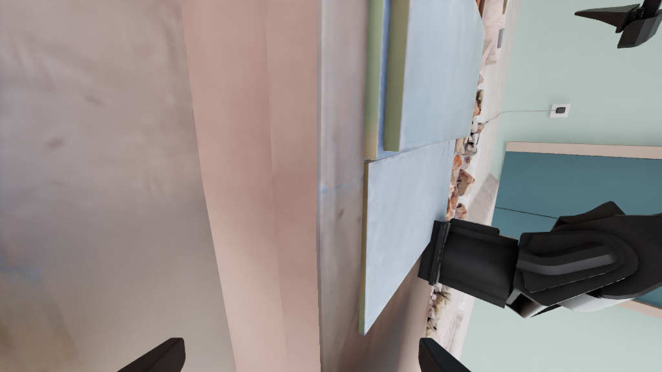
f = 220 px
Query: Looking at this photo, what's the depth of the point at (144, 201)?
a) 169 millimeters b) 81 millimeters
Result: a
Query: Can you tell how far the pale blue tile at (421, 175) is from the camera?
a) 168 millimeters b) 48 millimeters c) 26 millimeters d) 90 millimeters
Result: a
Query: Estimate the extra distance from the camera to the point at (435, 299) compared with the point at (370, 288).
a) 279 millimeters b) 494 millimeters c) 158 millimeters
Result: b
Query: Tell me the distance from the viewpoint to the point at (67, 16).
a) 264 millimeters b) 127 millimeters
Result: b
Query: please estimate depth for the point at (452, 232)
a) 226 millimeters b) 76 millimeters c) 44 millimeters d) 131 millimeters
Result: a
Query: Any idea how far the point at (370, 288) is from the pale blue tile at (421, 175)?
a) 90 millimeters b) 136 millimeters
Result: a
Query: How far away does the point at (490, 55) sit from the point where this was shot?
a) 785 millimeters b) 470 millimeters c) 1313 millimeters d) 281 millimeters
Result: b
Query: How far does the point at (68, 237) lie from the point of view of this shot?
a) 86 millimeters b) 31 millimeters c) 142 millimeters d) 52 millimeters
Result: c
